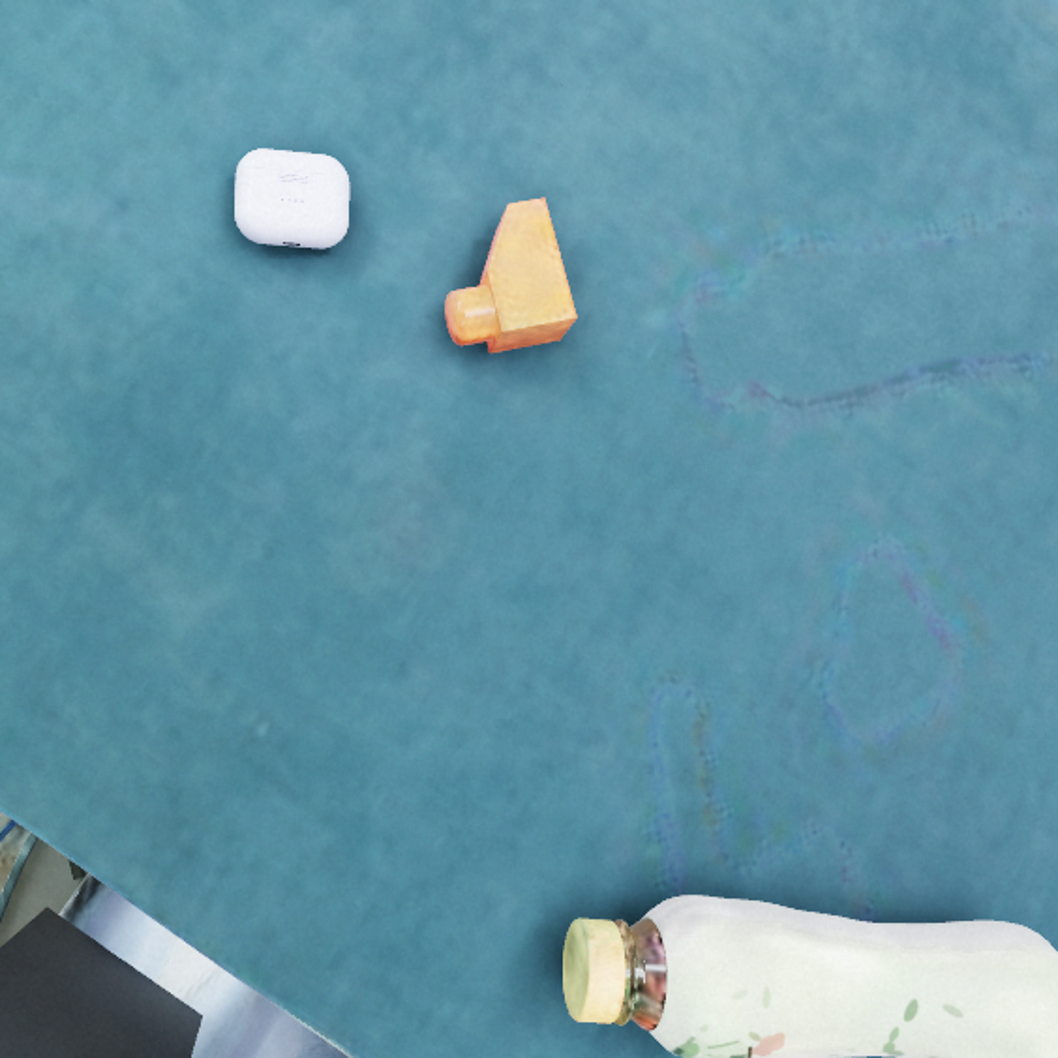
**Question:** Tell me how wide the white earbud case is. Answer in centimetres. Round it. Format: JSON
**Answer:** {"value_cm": 5}

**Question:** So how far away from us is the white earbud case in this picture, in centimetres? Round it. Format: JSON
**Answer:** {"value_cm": 46}

